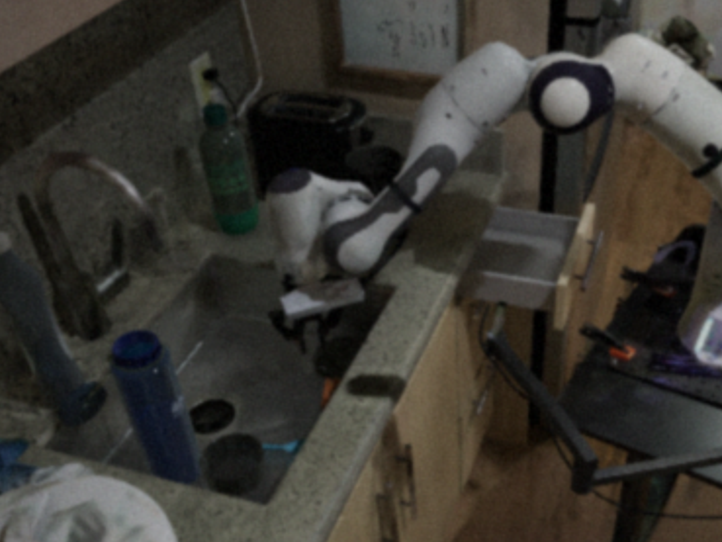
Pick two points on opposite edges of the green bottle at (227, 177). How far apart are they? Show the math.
True size ≈ 22.1 cm
Opposite edges: (216, 125), (241, 234)
Size in the image = √((241 - 216)² + (234 - 125)²) = 112 px
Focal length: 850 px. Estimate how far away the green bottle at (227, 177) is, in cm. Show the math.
Distance = focal length · true size / size in the image = 850 · 22.1 / 112 = 167.7 cm
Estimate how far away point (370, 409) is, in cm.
130.9
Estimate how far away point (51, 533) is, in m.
0.835
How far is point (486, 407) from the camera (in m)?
2.224
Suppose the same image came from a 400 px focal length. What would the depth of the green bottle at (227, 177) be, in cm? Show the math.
Distance = focal length · true size / size in the image = 400 · 22.1 / 112 = 78.9 cm
